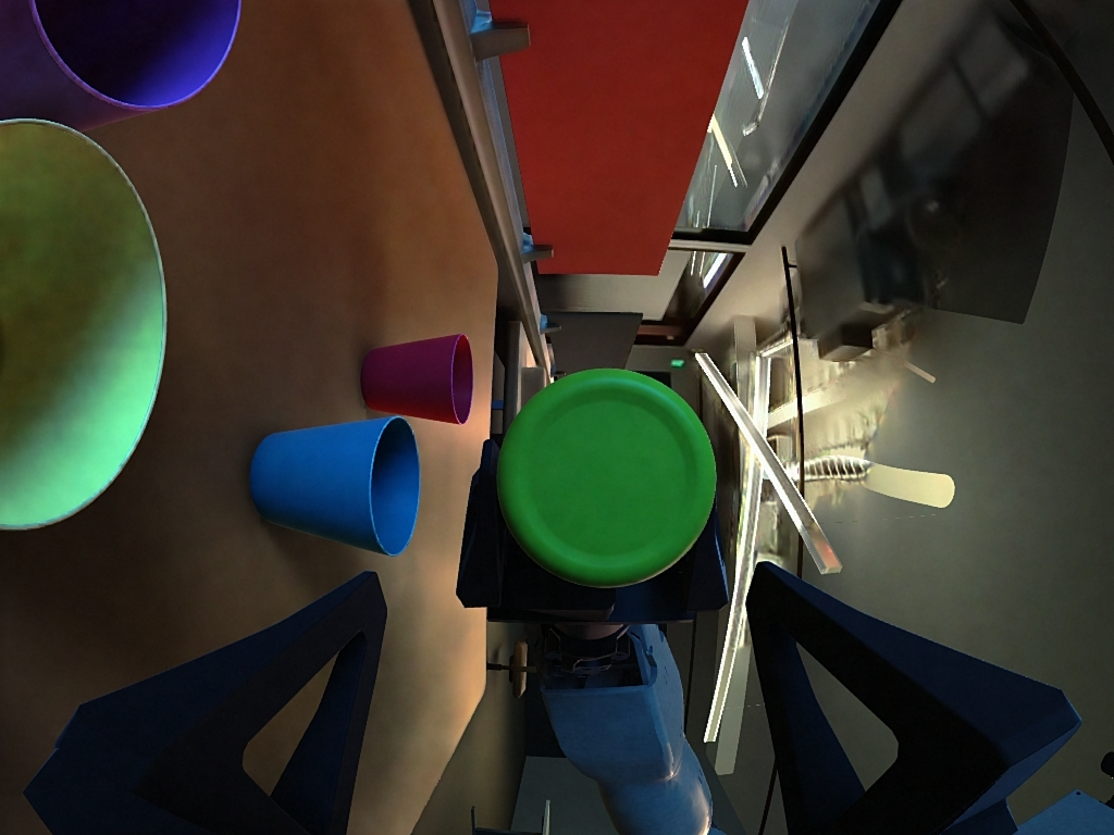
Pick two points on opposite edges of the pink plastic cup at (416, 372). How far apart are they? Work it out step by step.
True span ≈ 6.4 cm
Edges: (416, 341), (416, 417)
Span in the image = 417 - 341 = 76 px
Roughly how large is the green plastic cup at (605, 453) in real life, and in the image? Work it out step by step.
True span ≈ 5.4 cm
Edges: (605, 368), (605, 588)
Span in the image = 588 - 368 = 220 px
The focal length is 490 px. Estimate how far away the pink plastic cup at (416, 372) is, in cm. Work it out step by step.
Distance from the camera = focal length × true span / span in the image = 490 × 6.4 / 76 = 41.3 cm
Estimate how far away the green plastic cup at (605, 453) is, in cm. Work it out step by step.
Distance from the camera = focal length × true span / span in the image = 490 × 5.4 / 220 = 12.0 cm
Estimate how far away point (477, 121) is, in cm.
62.2
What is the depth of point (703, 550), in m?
0.18
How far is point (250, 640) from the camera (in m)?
0.07
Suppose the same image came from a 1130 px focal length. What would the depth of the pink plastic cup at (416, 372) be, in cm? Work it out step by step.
Distance from the camera = focal length × true span / span in the image = 1130 × 6.4 / 76 = 95.2 cm
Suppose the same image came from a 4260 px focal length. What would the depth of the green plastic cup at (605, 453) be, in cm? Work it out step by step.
Distance from the camera = focal length × true span / span in the image = 4260 × 5.4 / 220 = 104.6 cm
